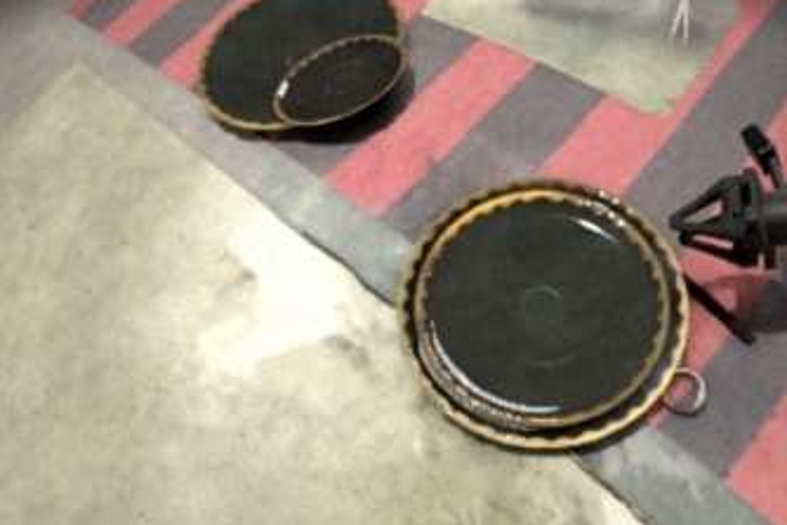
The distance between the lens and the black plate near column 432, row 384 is 774 mm.
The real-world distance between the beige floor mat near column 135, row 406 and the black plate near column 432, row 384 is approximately 400 mm.
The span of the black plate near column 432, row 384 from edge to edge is 344 mm.
